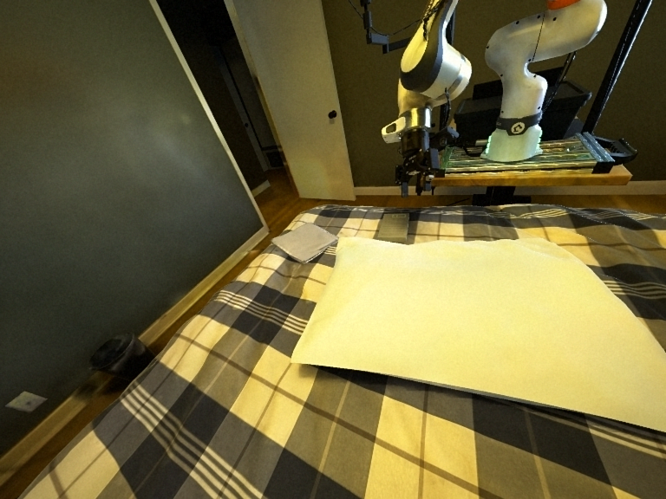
- the waste bin at pixel (120, 362) or the book at pixel (399, 226) in front: The book
- the white pillow at pixel (603, 363) camera range: 34.6 cm
- the book at pixel (399, 226) / the waste bin at pixel (120, 362) distance: 167.1 cm
- camera proximity the black equipment at pixel (483, 90) vs the grey folded cloth at pixel (298, 247): The grey folded cloth
- depth excess of the spot at pixel (153, 284) over the spot at pixel (296, 472): 117.7 cm
- the white pillow at pixel (603, 363) ↔ the black equipment at pixel (483, 90) distance: 134.2 cm
